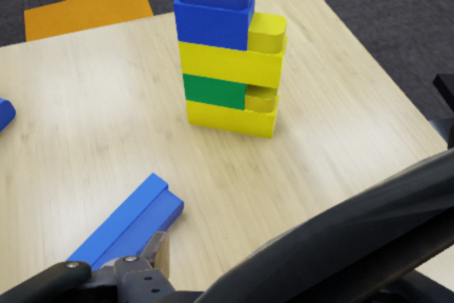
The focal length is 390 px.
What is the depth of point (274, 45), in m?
0.33
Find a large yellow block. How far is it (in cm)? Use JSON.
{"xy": [260, 118], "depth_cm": 40.8}
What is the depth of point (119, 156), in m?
0.42
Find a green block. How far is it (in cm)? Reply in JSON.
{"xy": [198, 86], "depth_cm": 39.3}
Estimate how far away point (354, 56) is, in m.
0.51
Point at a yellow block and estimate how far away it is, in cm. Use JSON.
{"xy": [254, 63], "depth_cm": 35.2}
